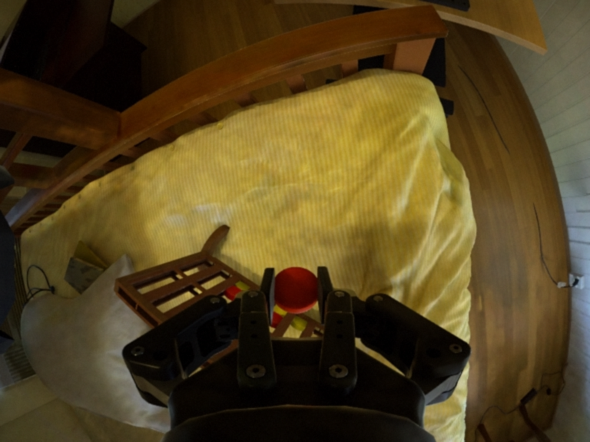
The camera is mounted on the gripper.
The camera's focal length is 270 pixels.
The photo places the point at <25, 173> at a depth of 379 mm.
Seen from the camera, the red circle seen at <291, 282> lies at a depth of 172 mm.
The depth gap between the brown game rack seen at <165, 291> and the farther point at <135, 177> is 225 mm.
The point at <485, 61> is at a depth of 1016 mm.
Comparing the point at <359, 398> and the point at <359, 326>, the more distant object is the point at <359, 326>.
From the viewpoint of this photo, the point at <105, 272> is 502 mm away.
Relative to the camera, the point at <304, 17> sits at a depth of 1242 mm.
